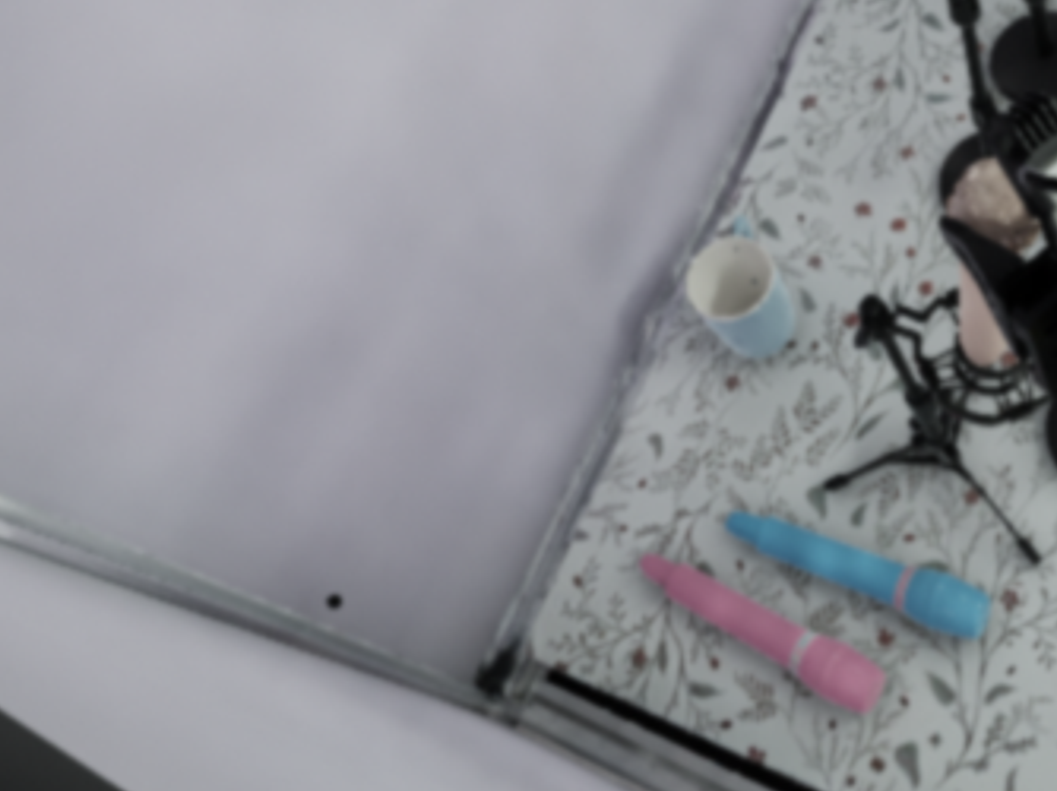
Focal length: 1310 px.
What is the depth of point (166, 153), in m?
0.76
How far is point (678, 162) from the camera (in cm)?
129.8
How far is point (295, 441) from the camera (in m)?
0.91
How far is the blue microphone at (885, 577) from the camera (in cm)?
111.9
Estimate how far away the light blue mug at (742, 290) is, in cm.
124.8
